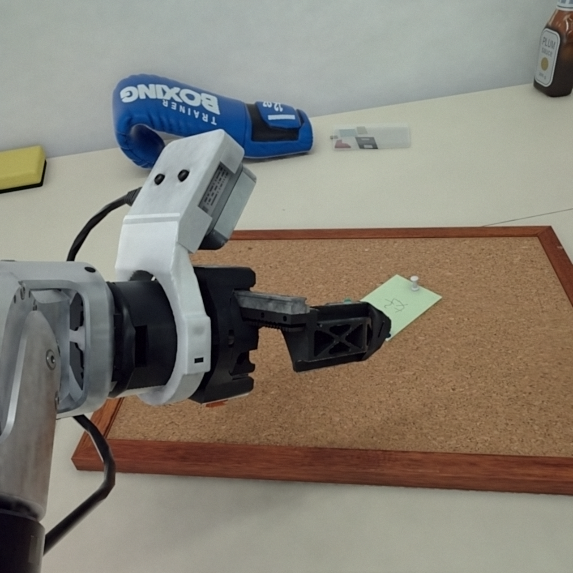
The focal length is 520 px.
Q1. What is the depth value of the clear plastic case at (x=348, y=138) in millimetres?
A1. 777

Q2. Quick check: how far is the surface at (x=371, y=328) from the clear plastic case at (x=348, y=138) in millimetres?
A2. 579

Q3. How far is the blue boxing glove at (x=149, y=103) from me, looking through this camera in millimetres?
A3. 688

Q4. whats closer to the camera the yellow sponge at (x=29, y=162) or the surface at (x=472, y=382)
A4. surface at (x=472, y=382)

Q5. Where along the depth axis is the surface at (x=455, y=353), counting from the camera in millimetres?
A5. 415

Q6. How far does the camera sit from the surface at (x=335, y=533) in millimetres?
A6. 323

Q7. The surface at (x=492, y=341) — depth in millimetres?
A7. 422

Q8. Order the surface at (x=167, y=289) and the surface at (x=371, y=328) by distance to the camera: which is closest?
A8. surface at (x=167, y=289)

